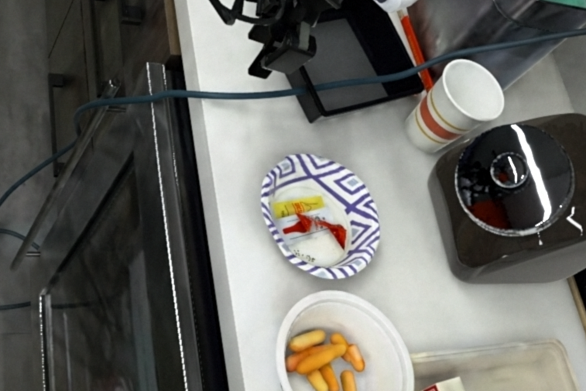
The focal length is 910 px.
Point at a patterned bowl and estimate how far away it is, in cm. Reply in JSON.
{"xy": [326, 248], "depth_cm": 104.2}
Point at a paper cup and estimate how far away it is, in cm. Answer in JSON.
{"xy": [444, 105], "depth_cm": 110.3}
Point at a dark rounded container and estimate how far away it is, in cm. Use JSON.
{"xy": [526, 169], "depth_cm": 97.3}
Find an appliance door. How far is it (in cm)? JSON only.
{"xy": [109, 272], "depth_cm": 125.0}
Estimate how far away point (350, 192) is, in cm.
106.6
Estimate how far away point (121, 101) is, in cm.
113.7
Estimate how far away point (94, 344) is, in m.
1.29
